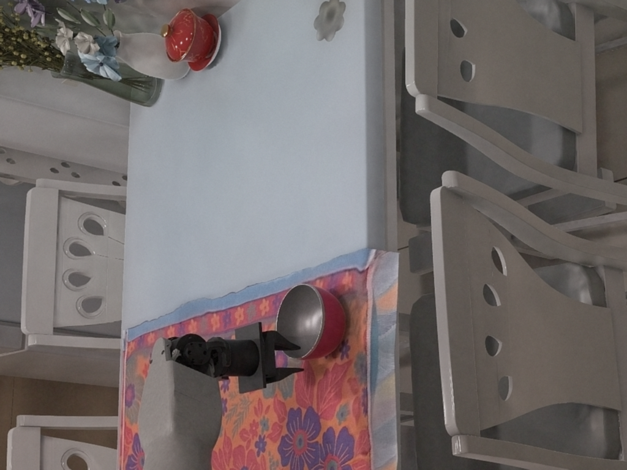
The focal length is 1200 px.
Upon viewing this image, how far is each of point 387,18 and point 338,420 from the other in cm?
73.4

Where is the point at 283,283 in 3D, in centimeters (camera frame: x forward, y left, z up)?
(211.1, 5.3, -8.5)

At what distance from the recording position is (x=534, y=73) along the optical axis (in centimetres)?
201.0

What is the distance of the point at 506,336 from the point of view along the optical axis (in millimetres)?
1669

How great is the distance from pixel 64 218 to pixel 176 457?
1145mm

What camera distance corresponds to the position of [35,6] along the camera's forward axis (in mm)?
2323

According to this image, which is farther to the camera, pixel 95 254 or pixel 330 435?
pixel 95 254

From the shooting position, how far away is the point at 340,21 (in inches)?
83.13

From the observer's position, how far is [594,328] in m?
1.932

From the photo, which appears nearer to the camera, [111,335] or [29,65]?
[29,65]

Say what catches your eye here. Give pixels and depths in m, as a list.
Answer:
- red teaware (174, 32): 2.378 m
- red tea cup (202, 50): 2.390 m
- steel bowl (310, 311): 1.999 m
- artificial flowers (96, 57): 2.396 m
- dried yellow flowers (9, 40): 2.373 m
- white chair (43, 287): 2.586 m

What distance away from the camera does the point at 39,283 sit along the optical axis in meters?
2.585

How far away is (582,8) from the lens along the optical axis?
2.163 meters

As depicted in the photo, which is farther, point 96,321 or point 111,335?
point 111,335

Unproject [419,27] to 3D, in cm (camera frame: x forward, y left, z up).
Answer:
(169.5, -14.9, 29.2)

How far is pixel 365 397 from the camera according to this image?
187.8 cm

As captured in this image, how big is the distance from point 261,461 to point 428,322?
416 mm

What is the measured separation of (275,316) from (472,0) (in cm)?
64.8
